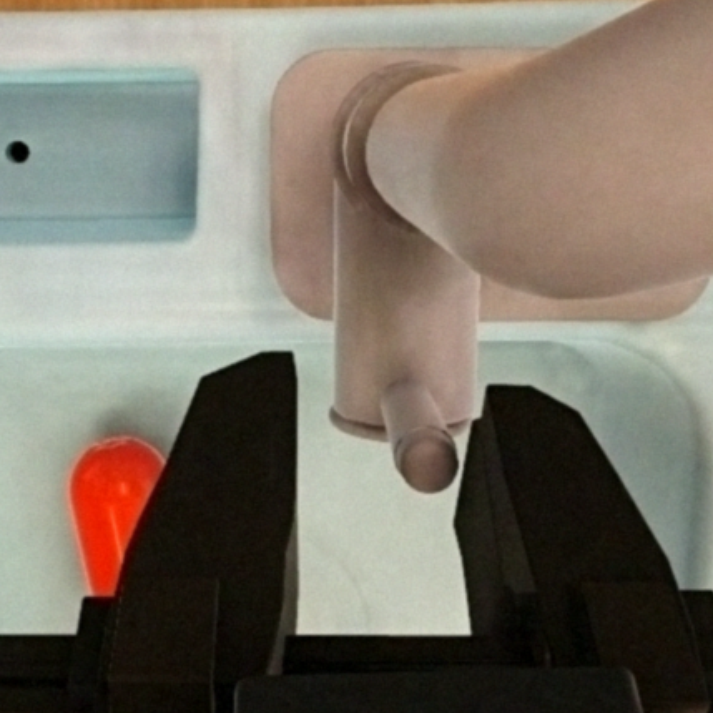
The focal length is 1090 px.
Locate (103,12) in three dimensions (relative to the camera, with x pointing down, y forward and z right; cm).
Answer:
(-6.9, 21.5, -5.1)

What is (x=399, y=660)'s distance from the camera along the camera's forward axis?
0.117 meters

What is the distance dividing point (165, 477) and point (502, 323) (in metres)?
0.121

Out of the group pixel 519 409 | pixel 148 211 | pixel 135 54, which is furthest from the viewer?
pixel 148 211

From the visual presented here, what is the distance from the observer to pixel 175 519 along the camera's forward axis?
118 mm

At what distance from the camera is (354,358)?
7.05 inches

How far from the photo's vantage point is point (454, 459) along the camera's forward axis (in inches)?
5.75

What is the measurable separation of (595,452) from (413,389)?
0.137ft

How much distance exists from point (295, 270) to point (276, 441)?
89 mm

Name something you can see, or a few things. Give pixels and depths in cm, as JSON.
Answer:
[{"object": "toy faucet knob", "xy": [426, 454], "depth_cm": 14.5}]

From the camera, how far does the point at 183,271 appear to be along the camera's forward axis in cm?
22.4

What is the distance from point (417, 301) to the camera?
6.84 inches

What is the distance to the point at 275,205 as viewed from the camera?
211mm

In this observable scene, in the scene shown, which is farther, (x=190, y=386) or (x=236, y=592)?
(x=190, y=386)

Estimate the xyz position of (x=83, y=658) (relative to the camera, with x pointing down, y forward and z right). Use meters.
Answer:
(0.031, 0.111, -0.028)

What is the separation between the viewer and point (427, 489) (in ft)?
0.480

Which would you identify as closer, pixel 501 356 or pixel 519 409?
pixel 519 409

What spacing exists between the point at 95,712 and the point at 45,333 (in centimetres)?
13.4
